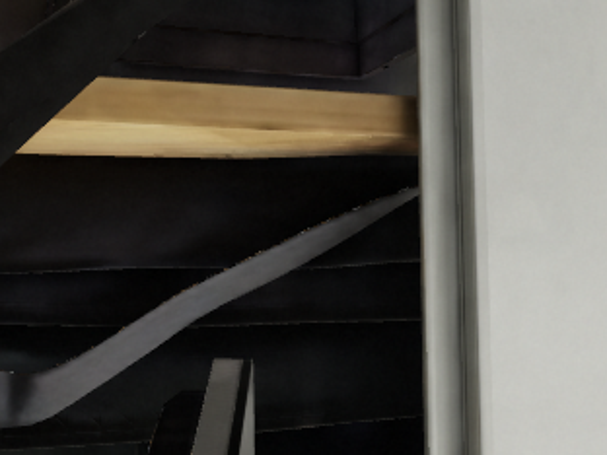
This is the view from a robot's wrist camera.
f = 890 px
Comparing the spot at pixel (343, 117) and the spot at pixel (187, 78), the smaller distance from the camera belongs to the spot at pixel (343, 117).
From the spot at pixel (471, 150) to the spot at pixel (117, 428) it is 12.2 inches.
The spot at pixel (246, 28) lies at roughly 42.9 inches from the camera.
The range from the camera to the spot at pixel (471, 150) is 18.5 inches.
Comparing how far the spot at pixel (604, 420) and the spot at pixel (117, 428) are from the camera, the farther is the spot at pixel (117, 428).
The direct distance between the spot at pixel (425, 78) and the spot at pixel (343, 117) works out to 2.0 inches.
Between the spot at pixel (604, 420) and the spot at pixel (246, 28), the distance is 29.0 inches.
